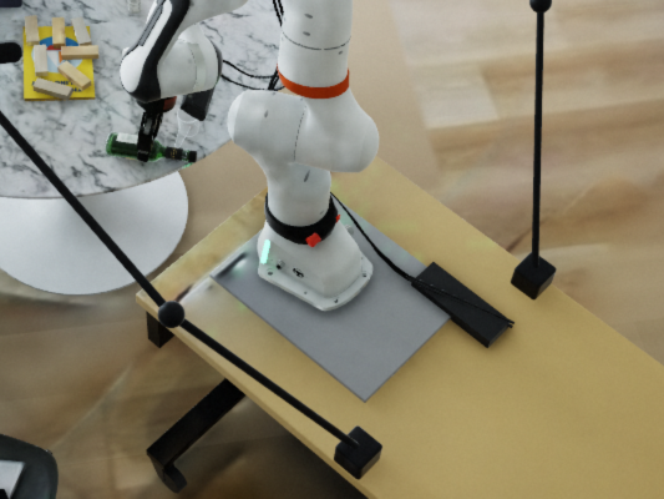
<question>Looking from the camera, how much further away is the surface at column 189, row 440 than the surface at column 295, row 198? Use feet.</question>
<answer>2.1 feet</answer>
<question>From this vantage point, how far off is the surface at column 269, row 111? Use feet.</question>
<answer>7.2 feet</answer>
<question>For the surface at column 101, row 208 and the yellow rectangular slab seen at column 77, row 64, whose distance to the camera is larger?</question>
<answer>The surface at column 101, row 208</answer>
<question>If you measured from the camera, would the surface at column 6, row 221 or the green sauce bottle seen at column 116, row 147 be closer?</question>
<answer>The green sauce bottle seen at column 116, row 147</answer>
<question>How far does the camera sit from the surface at column 187, row 59? Use feet.</question>
<answer>7.6 feet</answer>
<question>Q: distance between the surface at column 6, row 221 and the green sauce bottle seen at column 116, row 147? Use feet.</question>
<answer>3.0 feet</answer>
